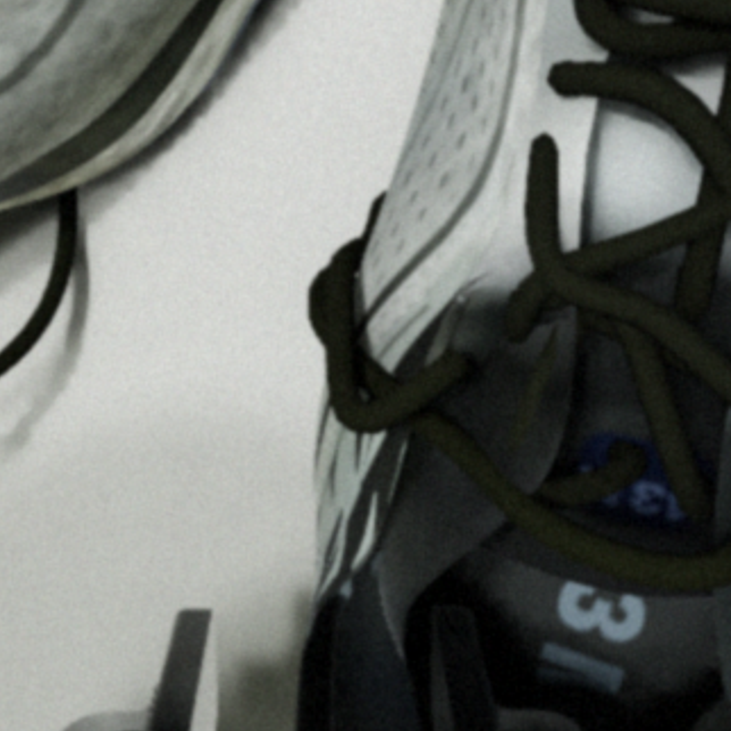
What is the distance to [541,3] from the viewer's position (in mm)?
150

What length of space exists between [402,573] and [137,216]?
12.2 cm

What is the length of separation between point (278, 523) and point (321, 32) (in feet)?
0.343

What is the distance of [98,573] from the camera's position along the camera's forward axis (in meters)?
0.275

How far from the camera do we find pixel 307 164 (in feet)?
0.771

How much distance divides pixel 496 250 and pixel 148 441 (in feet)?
0.454

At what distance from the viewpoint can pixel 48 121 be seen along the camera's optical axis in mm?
201

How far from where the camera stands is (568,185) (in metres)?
0.137

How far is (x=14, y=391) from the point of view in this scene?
0.267 metres

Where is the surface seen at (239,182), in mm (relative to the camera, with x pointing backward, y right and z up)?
(-240, -26, 37)

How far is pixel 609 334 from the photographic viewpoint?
13.8cm

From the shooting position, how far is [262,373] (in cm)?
25.0

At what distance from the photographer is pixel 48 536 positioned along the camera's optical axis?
276 mm

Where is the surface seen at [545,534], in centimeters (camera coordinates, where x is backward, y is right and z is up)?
(-13.0, 2.0, -1.9)

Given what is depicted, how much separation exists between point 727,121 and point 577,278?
0.088ft

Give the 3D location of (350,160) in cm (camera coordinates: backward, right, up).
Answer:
(-23.3, -0.3, 4.0)

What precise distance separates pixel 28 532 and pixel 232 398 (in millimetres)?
65
